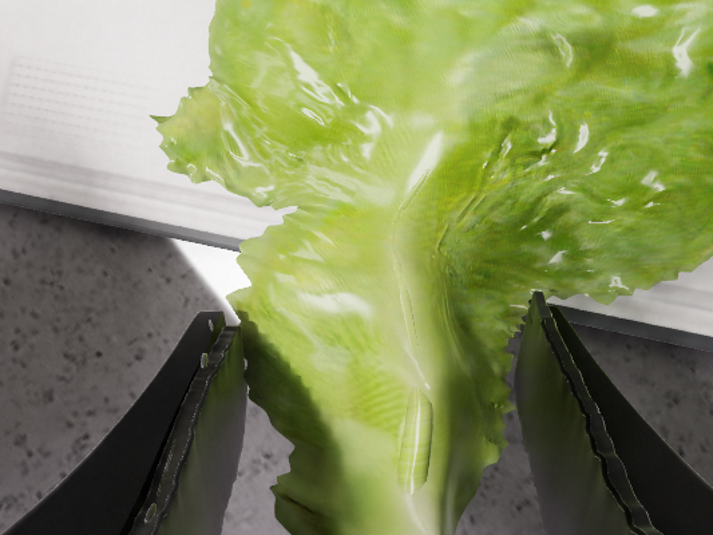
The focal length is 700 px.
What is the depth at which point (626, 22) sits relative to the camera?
12.6 cm

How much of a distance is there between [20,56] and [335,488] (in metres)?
0.185

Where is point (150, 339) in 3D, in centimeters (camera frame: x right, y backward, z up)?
(-6.7, -22.9, -2.3)

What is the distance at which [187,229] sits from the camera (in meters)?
0.219

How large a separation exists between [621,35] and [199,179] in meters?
0.085

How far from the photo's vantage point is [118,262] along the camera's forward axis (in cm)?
23.2

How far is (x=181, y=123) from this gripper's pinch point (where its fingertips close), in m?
0.059

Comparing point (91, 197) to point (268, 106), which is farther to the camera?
point (91, 197)

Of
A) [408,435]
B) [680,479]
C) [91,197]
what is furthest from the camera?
[91,197]

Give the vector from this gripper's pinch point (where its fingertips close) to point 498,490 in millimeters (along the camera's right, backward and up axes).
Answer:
(39, -75, -53)

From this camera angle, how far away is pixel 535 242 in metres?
0.137

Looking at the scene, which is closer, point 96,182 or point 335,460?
point 335,460

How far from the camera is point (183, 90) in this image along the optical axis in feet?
0.721

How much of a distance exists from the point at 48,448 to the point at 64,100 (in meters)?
0.115

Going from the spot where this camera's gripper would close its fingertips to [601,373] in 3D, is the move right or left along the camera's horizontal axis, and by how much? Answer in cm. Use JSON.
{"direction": "right", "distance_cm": 3.5}

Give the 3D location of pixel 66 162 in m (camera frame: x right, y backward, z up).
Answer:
(-0.093, -0.226, 0.034)

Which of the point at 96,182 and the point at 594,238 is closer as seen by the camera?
the point at 594,238

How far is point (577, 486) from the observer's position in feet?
0.329

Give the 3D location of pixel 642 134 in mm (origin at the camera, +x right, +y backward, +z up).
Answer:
(52, -125, 24)

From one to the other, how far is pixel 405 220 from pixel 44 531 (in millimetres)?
76

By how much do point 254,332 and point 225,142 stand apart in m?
0.040

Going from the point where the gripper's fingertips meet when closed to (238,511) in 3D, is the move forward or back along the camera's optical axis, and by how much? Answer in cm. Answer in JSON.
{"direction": "forward", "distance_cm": 8.8}

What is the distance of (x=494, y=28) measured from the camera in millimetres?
130

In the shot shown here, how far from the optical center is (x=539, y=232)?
0.447ft

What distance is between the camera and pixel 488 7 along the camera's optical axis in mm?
132

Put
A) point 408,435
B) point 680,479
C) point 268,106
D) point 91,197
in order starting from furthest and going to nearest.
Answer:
1. point 91,197
2. point 268,106
3. point 408,435
4. point 680,479

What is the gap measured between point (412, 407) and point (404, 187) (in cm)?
4.0
